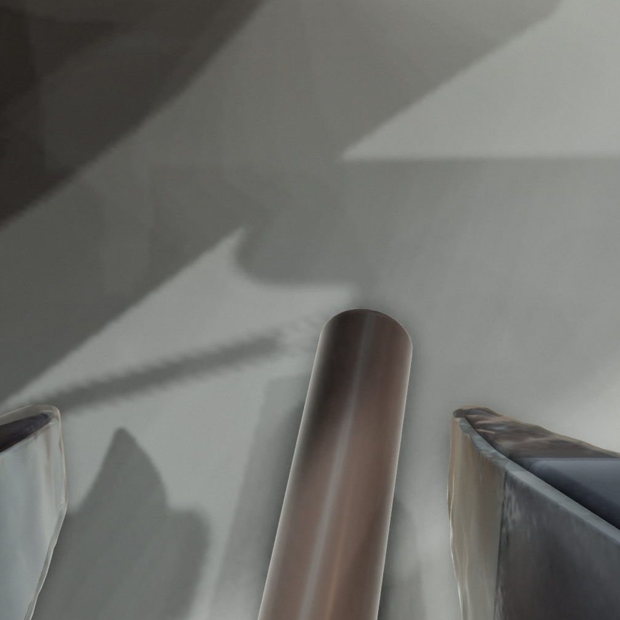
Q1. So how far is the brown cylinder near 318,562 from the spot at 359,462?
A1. 1.1 cm

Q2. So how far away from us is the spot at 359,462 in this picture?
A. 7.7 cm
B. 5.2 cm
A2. A.

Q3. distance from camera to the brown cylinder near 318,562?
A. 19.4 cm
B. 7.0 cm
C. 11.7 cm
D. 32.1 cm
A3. B.

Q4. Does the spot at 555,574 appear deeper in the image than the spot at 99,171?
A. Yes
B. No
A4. B.

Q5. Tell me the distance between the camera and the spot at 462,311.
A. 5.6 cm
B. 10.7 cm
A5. B.

